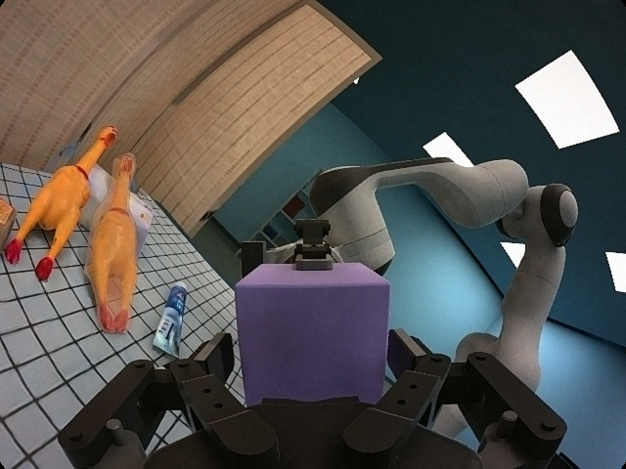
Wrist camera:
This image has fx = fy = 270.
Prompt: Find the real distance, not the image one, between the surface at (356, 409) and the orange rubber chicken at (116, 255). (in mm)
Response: Approx. 376 mm

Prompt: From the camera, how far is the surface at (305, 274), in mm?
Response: Approx. 139 mm

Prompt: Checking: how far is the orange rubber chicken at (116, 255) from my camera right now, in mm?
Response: Approx. 305 mm

